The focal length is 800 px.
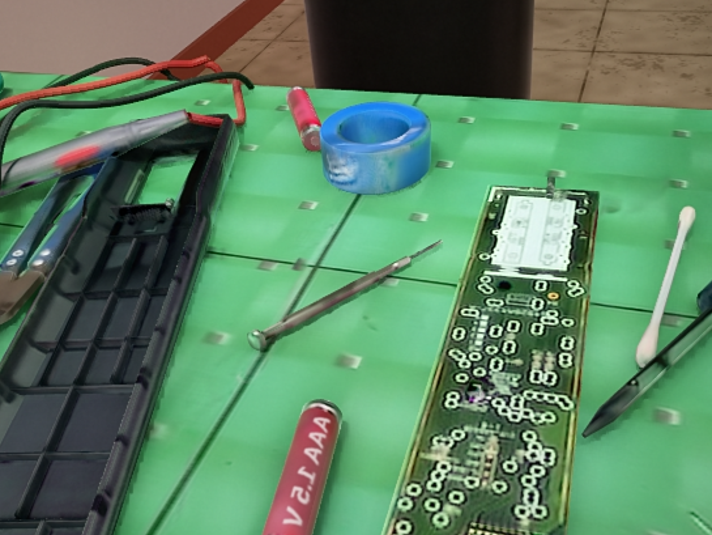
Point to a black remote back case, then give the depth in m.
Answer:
(41, 499), 0.185 m

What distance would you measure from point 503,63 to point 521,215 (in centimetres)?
19.1

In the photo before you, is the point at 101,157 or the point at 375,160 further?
the point at 101,157

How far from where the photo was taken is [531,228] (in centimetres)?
25.5

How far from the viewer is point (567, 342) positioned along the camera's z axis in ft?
0.694

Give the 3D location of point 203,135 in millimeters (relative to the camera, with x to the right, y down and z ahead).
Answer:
(-62, -53, 322)

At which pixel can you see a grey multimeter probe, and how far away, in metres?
(69, 157), 0.293 metres

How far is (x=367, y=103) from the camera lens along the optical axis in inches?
11.96

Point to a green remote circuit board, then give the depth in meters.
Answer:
[487, 412], 0.195 meters

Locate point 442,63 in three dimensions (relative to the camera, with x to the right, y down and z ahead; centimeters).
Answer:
(4.4, -10.5, 41.2)

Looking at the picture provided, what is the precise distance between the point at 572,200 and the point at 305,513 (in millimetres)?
146

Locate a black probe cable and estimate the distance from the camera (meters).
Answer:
(5, 128), 0.276 meters

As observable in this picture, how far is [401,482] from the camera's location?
18.1 cm

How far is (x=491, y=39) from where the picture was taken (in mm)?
415

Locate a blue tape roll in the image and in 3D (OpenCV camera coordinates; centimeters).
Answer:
(386,132), at (1.1, -5.1, 30.4)

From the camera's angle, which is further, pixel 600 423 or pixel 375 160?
pixel 375 160

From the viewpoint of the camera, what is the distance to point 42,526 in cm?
17.5

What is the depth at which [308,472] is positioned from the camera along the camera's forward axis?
17.5 centimetres

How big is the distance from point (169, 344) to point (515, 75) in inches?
11.30

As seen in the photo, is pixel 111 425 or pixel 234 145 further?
pixel 234 145

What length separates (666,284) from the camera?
0.736 ft

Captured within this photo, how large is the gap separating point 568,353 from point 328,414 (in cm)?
6.5
